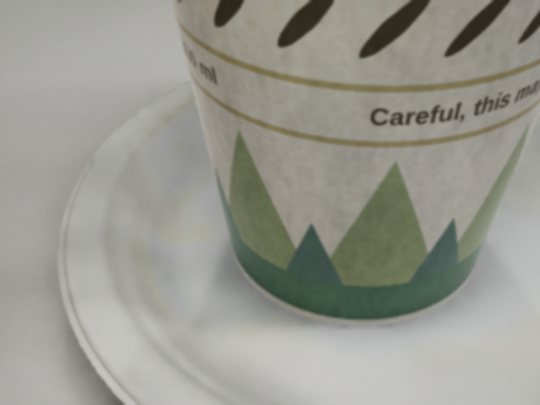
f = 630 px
Using depth, how far is point (297, 89) from point (177, 291)? Answer: 6.5cm
Compared with point (409, 331), is point (297, 89) closer to the camera? Answer: yes
In this photo, does point (135, 281) lie less than 30cm from the point the shot was taken from? Answer: yes
Depth to point (17, 355), please. Answer: 12.9cm
Please tell me whether point (177, 291) or point (460, 204) is farther from the camera. Answer: point (177, 291)
Find the real distance, not the image one, between point (409, 331) and point (135, 281). Answer: 5.7cm
Depth reading at point (341, 350)? Answer: 12.4cm
How far off is point (460, 204) from point (341, 350)? Answer: 3.9cm
